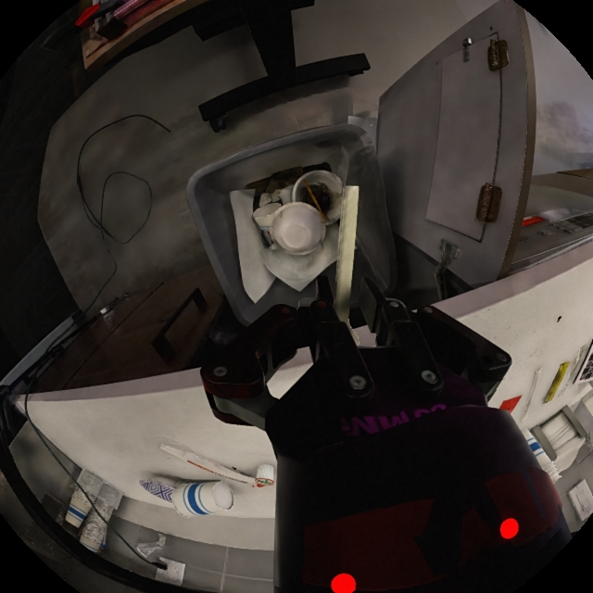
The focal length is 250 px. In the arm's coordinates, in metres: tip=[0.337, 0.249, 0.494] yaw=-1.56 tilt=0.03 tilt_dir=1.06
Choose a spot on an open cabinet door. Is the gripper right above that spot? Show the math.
Open cabinet door: at (435, 199)
Going straight down, the gripper lands at: (312, 203)
Offset right in the image ≈ 0.207 m
Offset up in the image ≈ 0.059 m
Image right, in the arm's axes = (cos(yaw), sin(yaw)) = (cos(-1.56), sin(-1.56)) = (0.011, -1.000)
Image up, in the arm's axes = (-sin(yaw), cos(yaw)) = (1.000, 0.011)
Move = offset right × image right + offset up × image up = 0.207 × (0.011, -1.000) + 0.059 × (1.000, 0.011) = (0.061, -0.206) m
Goal = tip + move = (0.337, 0.249) + (0.061, -0.206) = (0.398, 0.043) m
Distance to move = √(0.061² + (-0.206)²) = 0.215 m
Lined up (within 0.02 m)? 0.215 ≥ 0.02, so no
